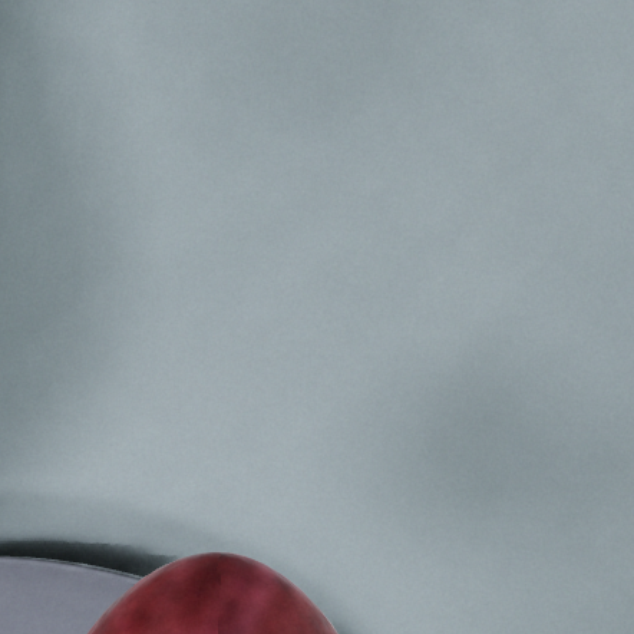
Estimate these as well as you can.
Depth estimate for point (471,53), please.
1: 893 millimetres
2: 210 millimetres
3: 433 millimetres
2: 210 millimetres
Is the distance from the camera to point (56,281) greater than the distance to point (626,618)?
1: Yes
2: No
2: No
From this vantage point, how far off is point (573,428)?
1: 129 millimetres
2: 249 millimetres
2: 249 millimetres
What is the depth value of point (13,455)?
1: 235 millimetres
2: 85 millimetres
3: 141 millimetres
4: 51 millimetres
1: 235 millimetres
Would you say point (324,215) sits under 500 millimetres away from the camera?
1: Yes
2: No
1: Yes
